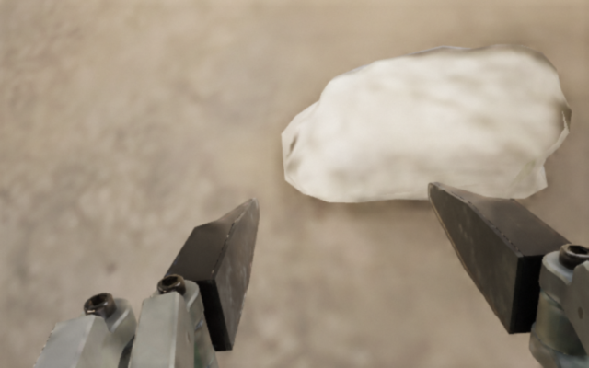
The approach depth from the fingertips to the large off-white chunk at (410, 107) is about 7 centimeters.
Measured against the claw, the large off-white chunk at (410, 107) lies right.
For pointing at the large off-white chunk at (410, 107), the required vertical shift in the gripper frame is up.
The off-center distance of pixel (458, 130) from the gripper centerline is 6 centimeters right.
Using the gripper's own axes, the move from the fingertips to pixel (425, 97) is 5 centimeters right, 3 centimeters up and 8 centimeters forward.
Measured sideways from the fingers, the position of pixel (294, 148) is 2 centimeters left.
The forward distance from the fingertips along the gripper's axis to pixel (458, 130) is 6 centimeters.
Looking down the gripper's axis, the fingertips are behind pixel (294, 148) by 9 centimeters.
